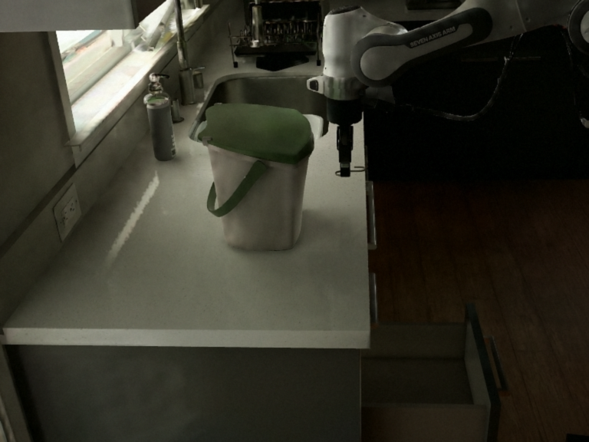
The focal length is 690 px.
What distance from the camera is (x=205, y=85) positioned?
2376 mm

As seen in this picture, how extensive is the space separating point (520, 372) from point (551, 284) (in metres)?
0.59

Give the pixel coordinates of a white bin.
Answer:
[253,163]

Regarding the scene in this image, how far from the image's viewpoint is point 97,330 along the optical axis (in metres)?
1.17

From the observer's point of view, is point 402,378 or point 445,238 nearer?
point 402,378

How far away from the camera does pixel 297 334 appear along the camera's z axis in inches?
44.92

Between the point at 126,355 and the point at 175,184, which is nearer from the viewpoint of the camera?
the point at 126,355

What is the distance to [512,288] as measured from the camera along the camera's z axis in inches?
110.69

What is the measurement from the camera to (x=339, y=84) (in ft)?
4.62

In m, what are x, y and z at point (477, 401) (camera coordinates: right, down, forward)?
(0.363, 0.358, 1.376)

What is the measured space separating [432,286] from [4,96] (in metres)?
2.01

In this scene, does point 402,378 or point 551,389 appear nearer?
point 402,378

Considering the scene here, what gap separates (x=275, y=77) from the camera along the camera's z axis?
249.1 cm

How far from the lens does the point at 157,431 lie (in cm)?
129.9

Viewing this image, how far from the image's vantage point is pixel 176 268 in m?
1.33

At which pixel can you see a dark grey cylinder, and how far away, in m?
(161,111), 1.733 m

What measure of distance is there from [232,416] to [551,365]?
59.45 inches

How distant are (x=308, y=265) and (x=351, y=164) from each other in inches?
18.90

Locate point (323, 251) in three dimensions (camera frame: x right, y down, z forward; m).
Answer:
(0.056, 0.059, 1.359)
